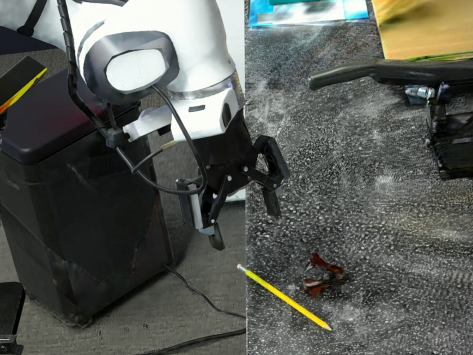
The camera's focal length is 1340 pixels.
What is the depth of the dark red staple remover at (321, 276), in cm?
176.3
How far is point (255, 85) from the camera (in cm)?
220.4
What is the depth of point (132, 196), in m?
3.033
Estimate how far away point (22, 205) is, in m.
2.923
